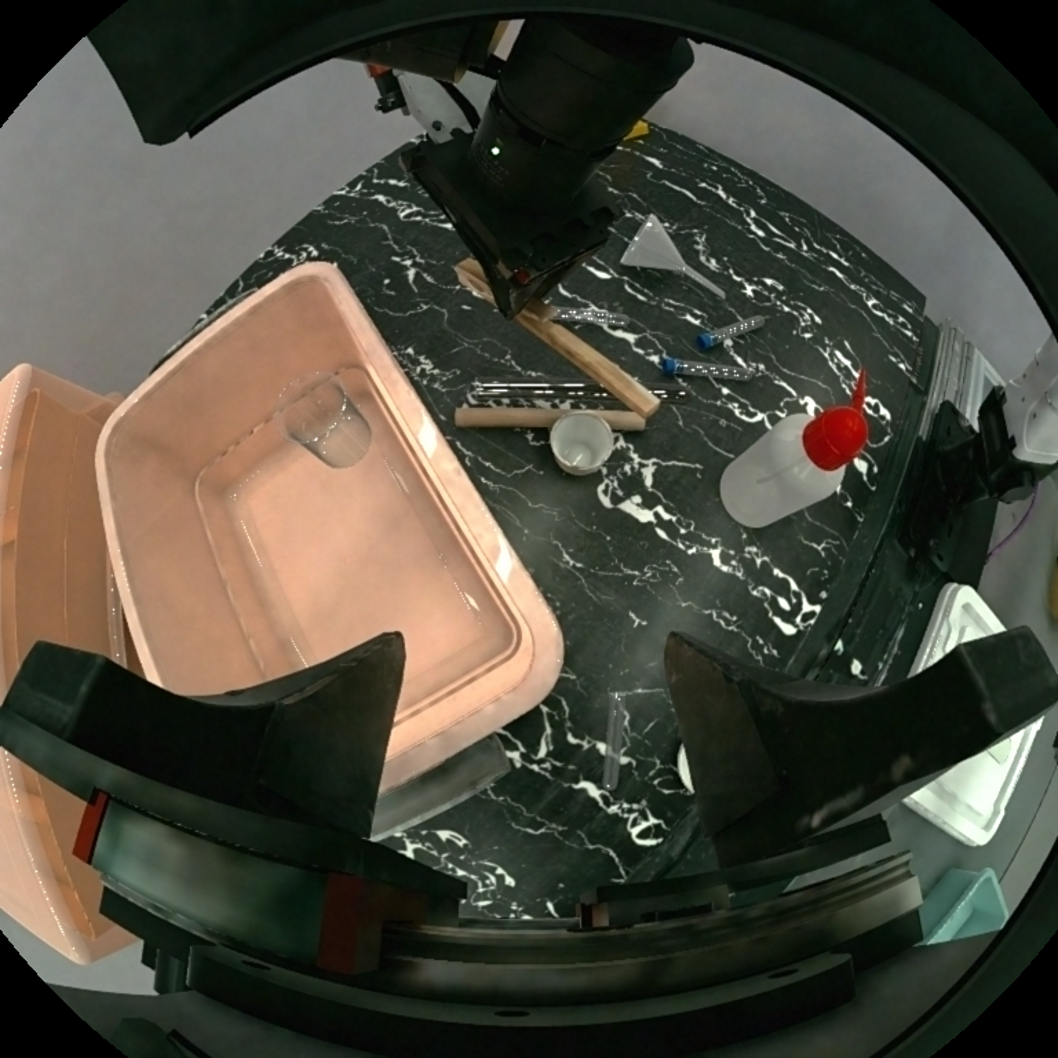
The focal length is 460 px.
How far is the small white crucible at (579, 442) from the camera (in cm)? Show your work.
Real size ≈ 4.7 cm
Edges: (558, 464), (603, 419)
Size in pixels = sqrt((603 - 558)^2 + (464 - 419)^2) = 64 px
Depth = focal length * real size / size in pixels = 460 * 4.7 / 64 = 33.8 cm
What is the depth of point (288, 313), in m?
0.251
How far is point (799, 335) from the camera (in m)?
0.383
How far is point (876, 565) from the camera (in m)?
0.338
